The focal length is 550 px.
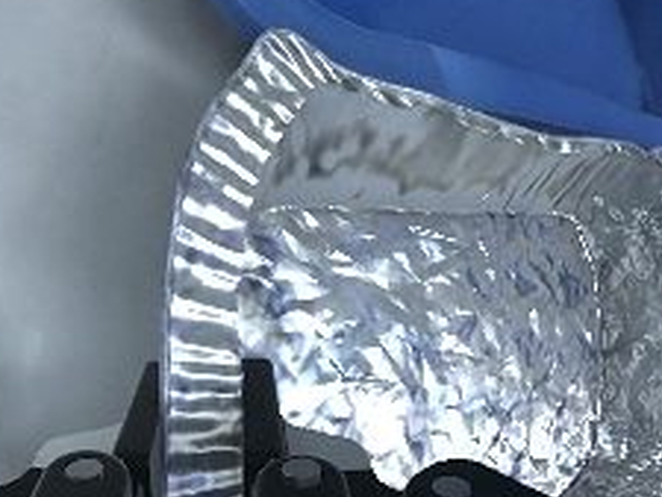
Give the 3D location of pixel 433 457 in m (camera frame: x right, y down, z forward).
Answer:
(0.033, 0.063, 0.159)

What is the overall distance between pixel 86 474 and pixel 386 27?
6.10 inches

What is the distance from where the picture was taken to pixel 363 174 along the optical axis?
0.139m

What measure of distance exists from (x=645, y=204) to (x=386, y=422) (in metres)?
0.137

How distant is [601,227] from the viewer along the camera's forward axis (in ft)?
0.686

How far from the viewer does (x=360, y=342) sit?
0.148 metres

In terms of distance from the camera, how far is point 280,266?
13.8cm

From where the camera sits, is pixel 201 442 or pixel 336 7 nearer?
pixel 201 442

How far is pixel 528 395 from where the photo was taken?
18.5 cm

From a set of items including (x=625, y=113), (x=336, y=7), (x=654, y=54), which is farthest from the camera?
(x=654, y=54)

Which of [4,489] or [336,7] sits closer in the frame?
[4,489]

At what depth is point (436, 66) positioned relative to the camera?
0.439 ft

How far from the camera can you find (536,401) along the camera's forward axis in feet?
0.615

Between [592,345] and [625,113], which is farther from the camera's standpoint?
[592,345]

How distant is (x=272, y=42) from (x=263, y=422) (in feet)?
0.221

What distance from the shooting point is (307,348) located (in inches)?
5.49

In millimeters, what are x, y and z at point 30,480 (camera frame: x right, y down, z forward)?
(-41, 33, 64)

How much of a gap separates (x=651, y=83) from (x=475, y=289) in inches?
7.57

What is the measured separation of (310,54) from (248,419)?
0.068 m

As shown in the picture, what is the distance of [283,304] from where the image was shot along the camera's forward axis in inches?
5.42

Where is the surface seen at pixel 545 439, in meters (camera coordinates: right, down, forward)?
(0.083, 0.071, 0.191)

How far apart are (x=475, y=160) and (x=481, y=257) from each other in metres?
0.042

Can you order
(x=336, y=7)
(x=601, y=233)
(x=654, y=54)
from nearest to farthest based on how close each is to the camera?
(x=336, y=7), (x=601, y=233), (x=654, y=54)
